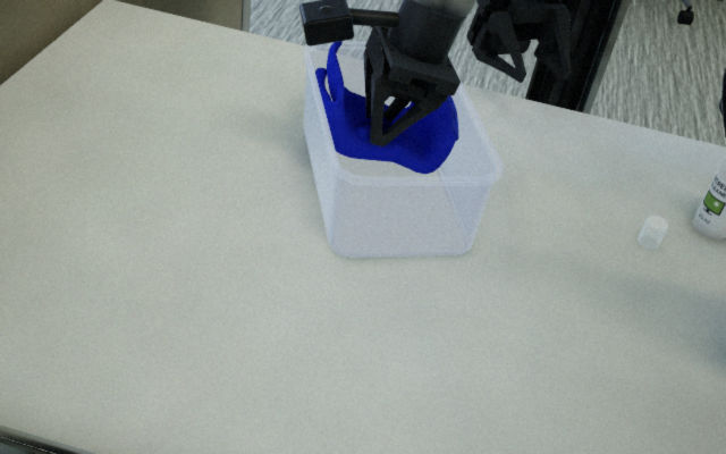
[INFO] camera range to the clear bottle cap located at (x=651, y=240): 0.815 meters
[INFO] the point at (x=132, y=131) distance from viewpoint: 0.858 meters
[INFO] the point at (x=631, y=350) vs the point at (x=477, y=44) farther: the point at (x=477, y=44)
[INFO] camera-to-point at (x=389, y=355) distance: 0.672 meters
[INFO] estimated depth of the point at (x=337, y=86): 0.769 meters
[INFO] the point at (x=406, y=321) camera range: 0.703 meters
[INFO] sensor-to-point at (x=185, y=426) distance: 0.595 meters
